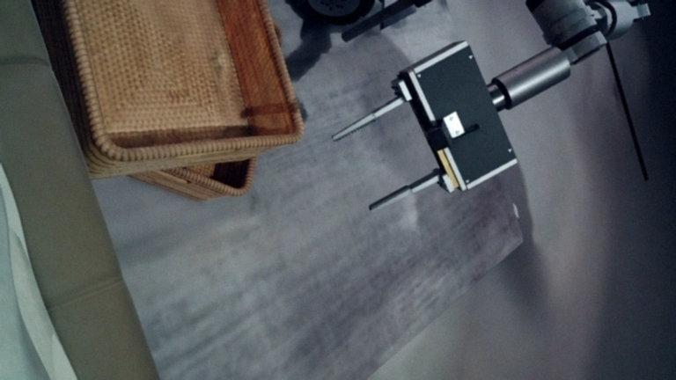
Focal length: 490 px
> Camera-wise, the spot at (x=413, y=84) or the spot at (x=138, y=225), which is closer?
the spot at (x=413, y=84)
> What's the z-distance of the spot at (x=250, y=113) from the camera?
785 millimetres
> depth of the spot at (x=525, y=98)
589 millimetres
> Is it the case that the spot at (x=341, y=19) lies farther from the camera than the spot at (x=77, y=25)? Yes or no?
yes
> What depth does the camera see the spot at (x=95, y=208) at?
503 millimetres
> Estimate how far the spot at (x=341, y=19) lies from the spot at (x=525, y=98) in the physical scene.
604 millimetres
